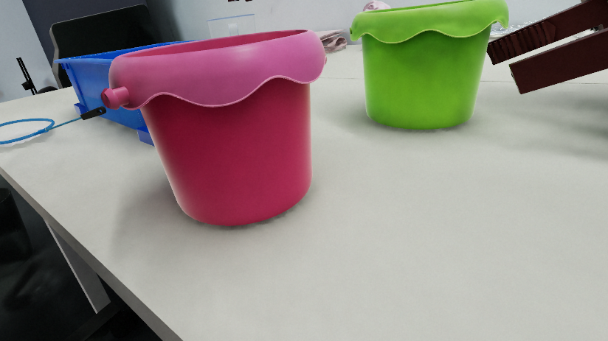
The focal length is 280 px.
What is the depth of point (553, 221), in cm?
13.4
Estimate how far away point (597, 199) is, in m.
0.143
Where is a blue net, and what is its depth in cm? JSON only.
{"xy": [14, 133], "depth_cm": 37.0}
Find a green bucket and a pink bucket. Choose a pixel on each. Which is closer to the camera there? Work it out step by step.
Green bucket: at (437, 82), depth: about 21.8 cm
Pink bucket: at (207, 109), depth: about 12.3 cm
Compare the depths: 12.3 < 21.8
Closer: pink bucket
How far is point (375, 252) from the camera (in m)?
0.130
